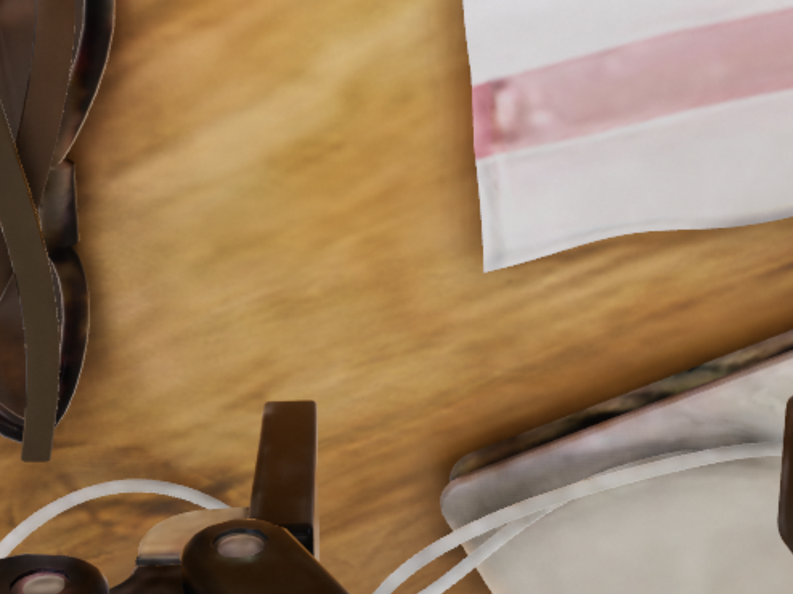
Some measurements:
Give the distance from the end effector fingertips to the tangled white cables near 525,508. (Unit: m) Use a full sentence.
The Euclidean distance from the gripper fingertips to the tangled white cables near 525,508 is 0.107 metres.

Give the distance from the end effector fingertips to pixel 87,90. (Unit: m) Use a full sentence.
The Euclidean distance from the gripper fingertips to pixel 87,90 is 0.118 metres.

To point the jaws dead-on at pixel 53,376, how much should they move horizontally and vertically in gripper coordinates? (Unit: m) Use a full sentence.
In the end effector's frame, pointing the fingers straight at pixel 53,376 calls for a shift of 0.090 metres left and 0.024 metres down.

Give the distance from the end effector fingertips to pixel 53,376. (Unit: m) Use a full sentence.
The Euclidean distance from the gripper fingertips to pixel 53,376 is 0.127 metres.

